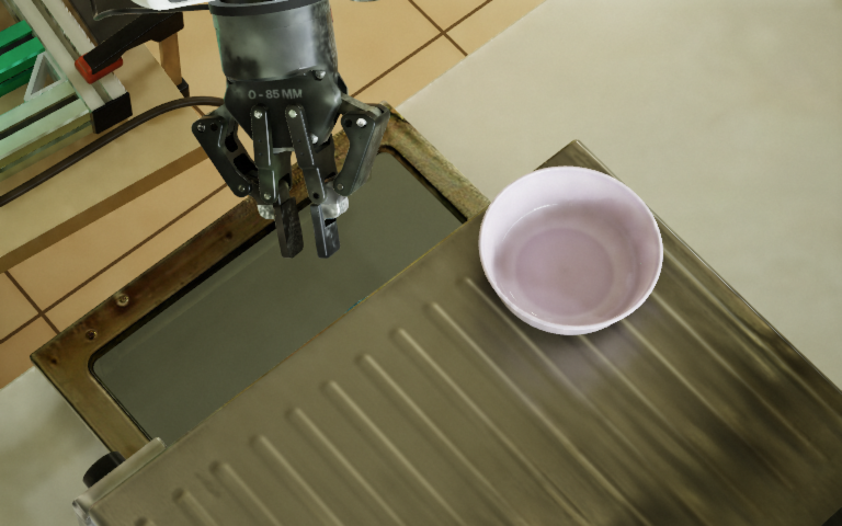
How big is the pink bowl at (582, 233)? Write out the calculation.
Actual size ≈ 11.2 cm
Edge pixels: (492, 287), (648, 209)
Size in the image = √((648 − 492)² + (287 − 209)²) = 174 px
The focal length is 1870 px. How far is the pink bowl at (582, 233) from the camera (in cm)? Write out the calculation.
Depth = focal length × actual size / size in the image = 1870 × 11.2 / 174 = 120.4 cm
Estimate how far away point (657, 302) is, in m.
1.212
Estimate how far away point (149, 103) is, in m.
1.747
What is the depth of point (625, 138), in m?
1.571
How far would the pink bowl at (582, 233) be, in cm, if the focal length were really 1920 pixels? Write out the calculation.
Depth = focal length × actual size / size in the image = 1920 × 11.2 / 174 = 123.6 cm
